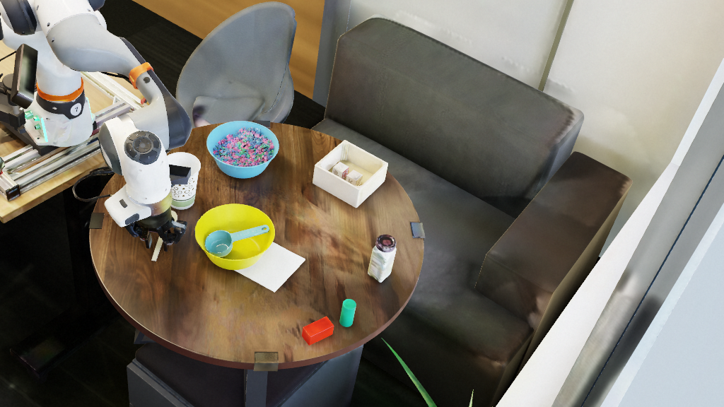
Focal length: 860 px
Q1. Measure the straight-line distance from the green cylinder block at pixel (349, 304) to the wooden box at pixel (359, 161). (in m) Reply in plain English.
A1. I get 0.50 metres.

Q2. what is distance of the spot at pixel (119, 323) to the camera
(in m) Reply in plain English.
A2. About 3.02 metres from the camera.

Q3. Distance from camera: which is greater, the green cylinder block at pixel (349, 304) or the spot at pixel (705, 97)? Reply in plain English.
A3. Probably the spot at pixel (705, 97).

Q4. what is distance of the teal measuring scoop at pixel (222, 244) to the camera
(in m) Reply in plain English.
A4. Roughly 1.93 metres.

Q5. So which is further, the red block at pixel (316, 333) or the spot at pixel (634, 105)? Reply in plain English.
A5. The spot at pixel (634, 105) is farther.

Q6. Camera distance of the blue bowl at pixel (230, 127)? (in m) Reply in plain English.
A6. The depth is 2.16 metres.

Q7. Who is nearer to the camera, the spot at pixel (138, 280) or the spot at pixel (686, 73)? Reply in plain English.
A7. Closer: the spot at pixel (138, 280)

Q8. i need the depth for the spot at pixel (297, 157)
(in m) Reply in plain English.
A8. Around 2.19 metres.

